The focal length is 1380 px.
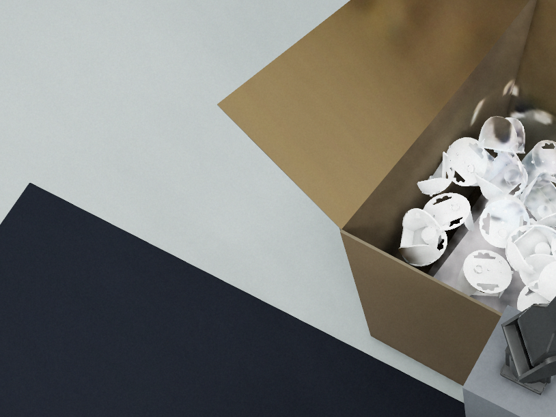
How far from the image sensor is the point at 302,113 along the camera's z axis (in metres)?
2.37

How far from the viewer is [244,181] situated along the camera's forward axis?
2.96 m

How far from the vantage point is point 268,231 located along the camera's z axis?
290.1 centimetres

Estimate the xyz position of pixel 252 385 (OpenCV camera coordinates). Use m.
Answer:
(-0.051, 0.355, 2.759)

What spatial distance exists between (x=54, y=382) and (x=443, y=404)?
0.79 metres

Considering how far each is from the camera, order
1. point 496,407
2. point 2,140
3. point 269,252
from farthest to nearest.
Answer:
point 2,140 → point 269,252 → point 496,407

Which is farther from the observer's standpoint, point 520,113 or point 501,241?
point 520,113

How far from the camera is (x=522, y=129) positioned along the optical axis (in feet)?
8.18

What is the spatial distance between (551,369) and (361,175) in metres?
0.61

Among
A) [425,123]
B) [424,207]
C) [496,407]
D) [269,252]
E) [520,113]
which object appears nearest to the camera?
[496,407]

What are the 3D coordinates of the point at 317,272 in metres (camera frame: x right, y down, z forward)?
(0.081, 0.133, 2.845)

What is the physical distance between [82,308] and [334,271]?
1.741ft

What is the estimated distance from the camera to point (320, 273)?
284.3 centimetres

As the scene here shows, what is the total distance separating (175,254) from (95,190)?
9.56 inches

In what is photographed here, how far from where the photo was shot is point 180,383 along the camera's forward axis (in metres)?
2.79

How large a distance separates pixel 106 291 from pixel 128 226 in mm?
155

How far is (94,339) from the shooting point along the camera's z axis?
285.5 cm

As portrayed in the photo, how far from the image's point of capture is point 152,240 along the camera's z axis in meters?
2.93

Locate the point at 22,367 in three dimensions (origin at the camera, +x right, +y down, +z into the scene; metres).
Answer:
(-0.524, 0.327, 2.854)

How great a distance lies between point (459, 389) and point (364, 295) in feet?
1.04

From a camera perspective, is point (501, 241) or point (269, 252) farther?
point (269, 252)

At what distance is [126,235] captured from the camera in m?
2.94

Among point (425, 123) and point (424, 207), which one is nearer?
point (425, 123)
